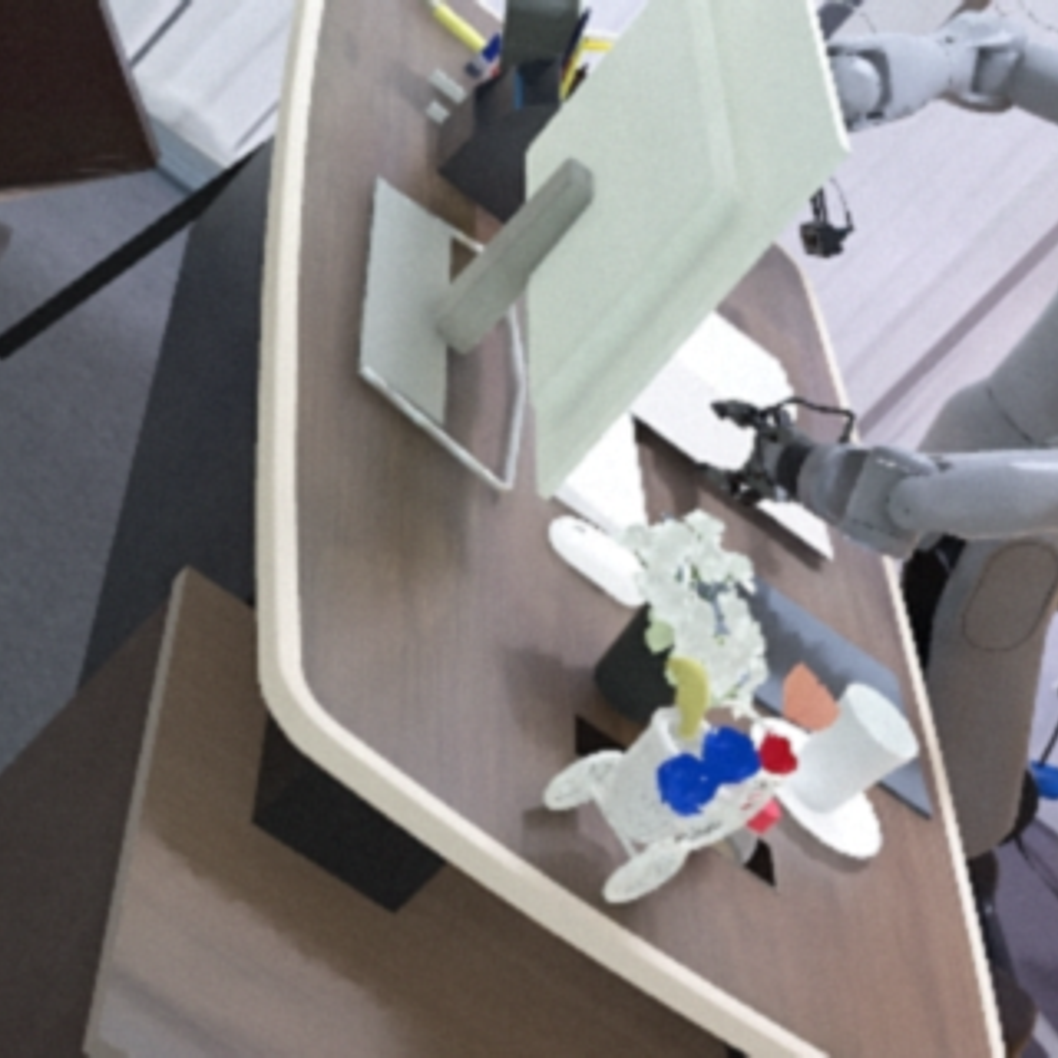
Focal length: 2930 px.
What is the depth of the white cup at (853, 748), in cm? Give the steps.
Physical size ≈ 12.9 cm
Endpoints: (800, 802), (895, 707)
Apparent size = √((895 - 800)² + (802 - 707)²) = 134 px
Distance from the camera = focal length · physical size / apparent size = 2930 · 12.9 / 134 = 282.1 cm
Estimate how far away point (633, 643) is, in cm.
254.5
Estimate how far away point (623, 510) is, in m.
2.851
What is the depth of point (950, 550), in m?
3.467
